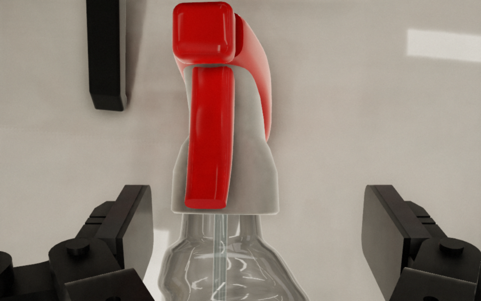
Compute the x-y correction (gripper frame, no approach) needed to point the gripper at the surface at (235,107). To line the gripper up with the surface at (235,107) in its own frame, it should move 7 mm left and 30 mm up.
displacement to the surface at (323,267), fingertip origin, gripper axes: 28 mm right, 41 mm down and 43 mm forward to get there.
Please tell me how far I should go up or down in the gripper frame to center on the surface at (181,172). You need 10 mm up.
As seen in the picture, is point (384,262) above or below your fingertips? Point (384,262) appears below the fingertips in the picture.
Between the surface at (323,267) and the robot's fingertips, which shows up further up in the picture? The robot's fingertips are further up in the picture.
